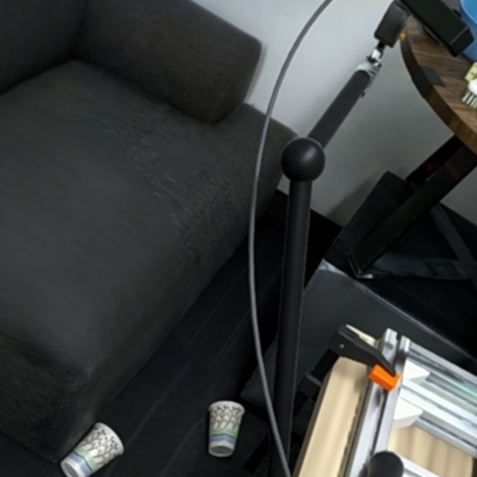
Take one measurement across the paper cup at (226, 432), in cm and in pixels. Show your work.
True span ≈ 13.2 cm
Edges: (226, 401), (226, 456)
Span in the image = 456 - 401 = 55 px
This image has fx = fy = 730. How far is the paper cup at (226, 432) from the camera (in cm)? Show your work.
Depth = focal length · true span / span in the image = 730 · 13.2 / 55 = 175.2 cm
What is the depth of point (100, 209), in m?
1.65
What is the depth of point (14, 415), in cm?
153.8
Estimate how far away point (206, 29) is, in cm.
200.6
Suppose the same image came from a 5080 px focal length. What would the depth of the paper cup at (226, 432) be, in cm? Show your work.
Depth = focal length · true span / span in the image = 5080 · 13.2 / 55 = 1219.2 cm
